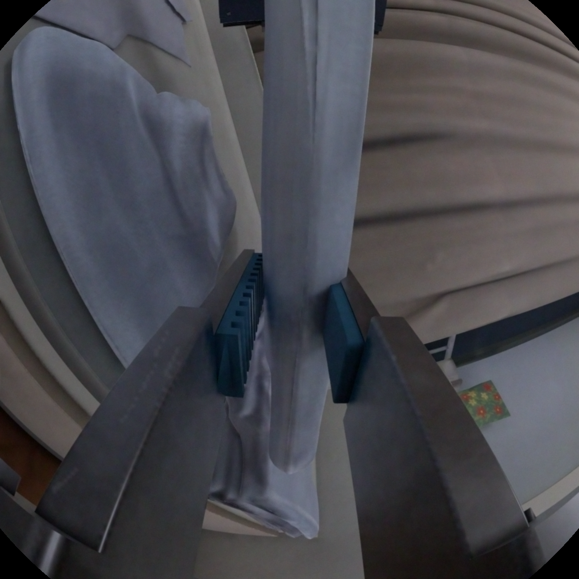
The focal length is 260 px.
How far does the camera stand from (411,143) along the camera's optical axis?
60.8 centimetres

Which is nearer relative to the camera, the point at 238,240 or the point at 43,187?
the point at 43,187

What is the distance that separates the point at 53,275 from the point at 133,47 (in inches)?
10.14

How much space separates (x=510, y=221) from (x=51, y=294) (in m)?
1.152

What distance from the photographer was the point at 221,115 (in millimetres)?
451

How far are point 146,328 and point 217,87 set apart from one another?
574 mm

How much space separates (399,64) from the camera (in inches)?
17.68

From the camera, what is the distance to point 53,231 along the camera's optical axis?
0.088 m

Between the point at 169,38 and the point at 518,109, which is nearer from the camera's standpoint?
the point at 169,38

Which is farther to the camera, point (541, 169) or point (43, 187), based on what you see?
point (541, 169)

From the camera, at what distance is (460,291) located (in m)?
0.858

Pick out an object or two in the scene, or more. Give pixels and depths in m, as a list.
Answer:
- pale cloth [121,154]: 0.122 m
- folded cloth [295,93]: 0.041 m

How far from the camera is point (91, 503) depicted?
0.41 inches

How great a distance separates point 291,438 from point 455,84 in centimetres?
90.0

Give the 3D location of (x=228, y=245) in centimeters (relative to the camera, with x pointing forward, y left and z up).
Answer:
(38.7, 9.4, 6.8)

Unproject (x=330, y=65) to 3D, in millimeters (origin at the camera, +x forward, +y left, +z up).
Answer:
(37, -8, 44)

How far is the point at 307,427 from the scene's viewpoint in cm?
9.0

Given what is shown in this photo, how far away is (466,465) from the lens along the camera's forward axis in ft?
0.050
